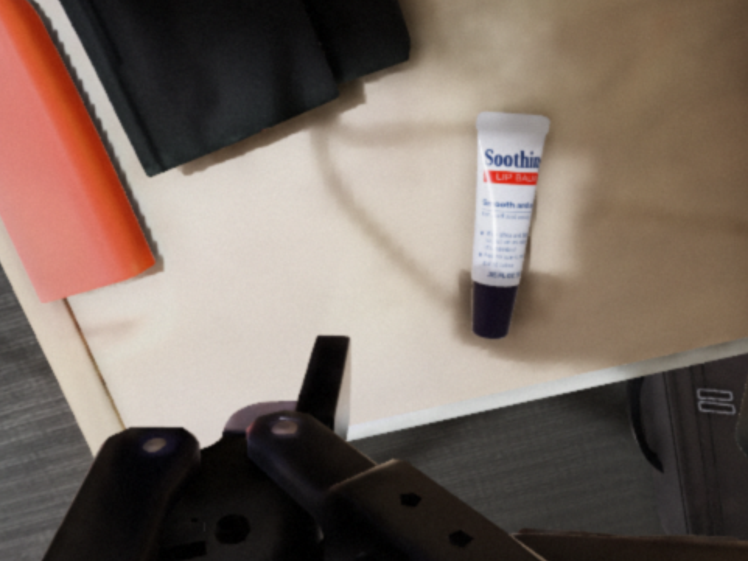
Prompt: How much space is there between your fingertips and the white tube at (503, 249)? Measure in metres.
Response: roughly 0.103m

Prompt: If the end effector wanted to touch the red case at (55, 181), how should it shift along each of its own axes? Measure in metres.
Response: 0.159m to the left; 0.022m up; 0.101m forward

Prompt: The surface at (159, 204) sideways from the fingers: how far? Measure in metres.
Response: 0.129m to the left

